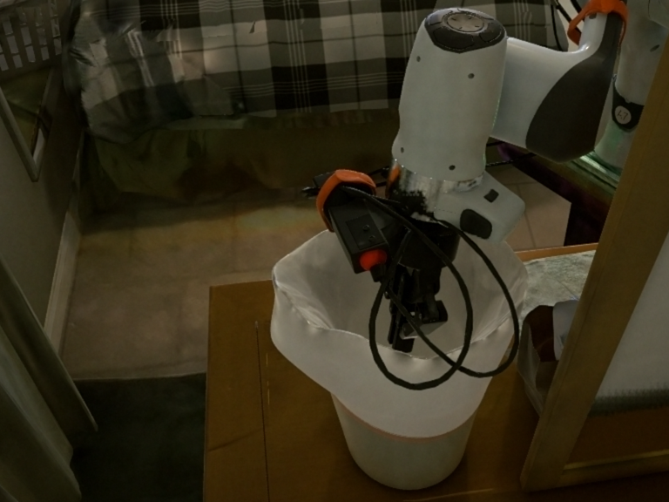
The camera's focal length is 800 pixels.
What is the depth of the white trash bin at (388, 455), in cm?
97.5
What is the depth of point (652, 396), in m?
0.85
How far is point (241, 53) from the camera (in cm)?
210.7
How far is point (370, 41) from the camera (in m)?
2.15
